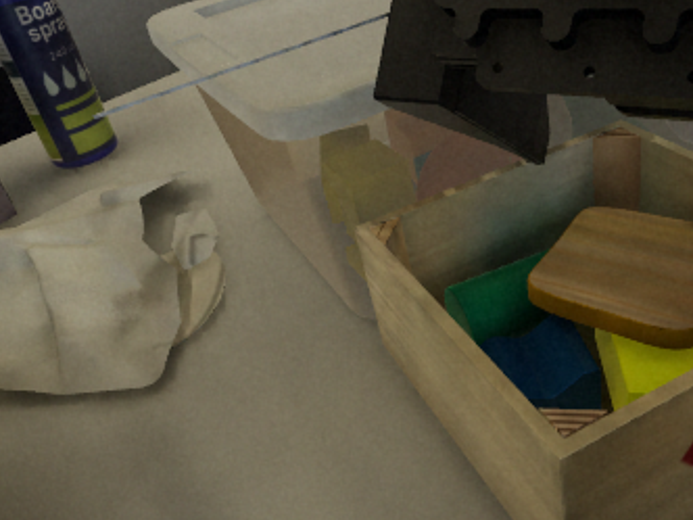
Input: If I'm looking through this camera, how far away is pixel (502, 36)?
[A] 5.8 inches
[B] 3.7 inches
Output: [A]
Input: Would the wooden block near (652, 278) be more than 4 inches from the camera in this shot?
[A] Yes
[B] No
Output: [A]
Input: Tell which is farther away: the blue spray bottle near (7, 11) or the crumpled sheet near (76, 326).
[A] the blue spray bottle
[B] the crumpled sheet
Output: [A]
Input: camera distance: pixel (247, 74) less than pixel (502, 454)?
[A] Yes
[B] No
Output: [B]
